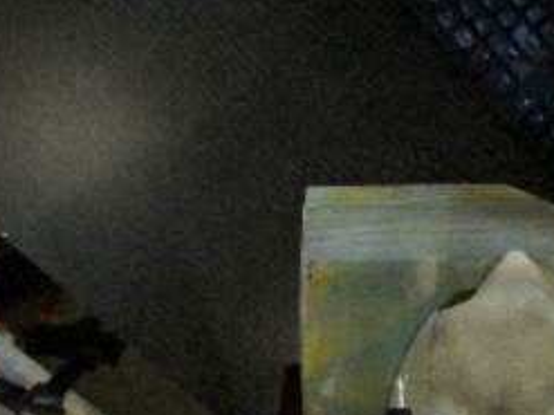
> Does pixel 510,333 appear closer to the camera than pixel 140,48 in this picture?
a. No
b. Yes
b. Yes
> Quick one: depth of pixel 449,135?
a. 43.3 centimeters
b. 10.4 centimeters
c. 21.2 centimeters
a. 43.3 centimeters
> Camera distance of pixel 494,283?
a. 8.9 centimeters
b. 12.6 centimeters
b. 12.6 centimeters
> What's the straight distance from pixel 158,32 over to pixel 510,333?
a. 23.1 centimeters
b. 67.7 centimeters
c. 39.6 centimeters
c. 39.6 centimeters
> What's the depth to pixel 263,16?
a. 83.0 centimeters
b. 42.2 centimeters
b. 42.2 centimeters
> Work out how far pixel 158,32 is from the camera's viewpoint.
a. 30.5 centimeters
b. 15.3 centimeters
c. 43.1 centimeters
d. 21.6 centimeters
c. 43.1 centimeters
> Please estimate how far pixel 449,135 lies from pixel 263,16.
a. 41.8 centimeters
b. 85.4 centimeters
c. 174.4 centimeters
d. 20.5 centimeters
d. 20.5 centimeters
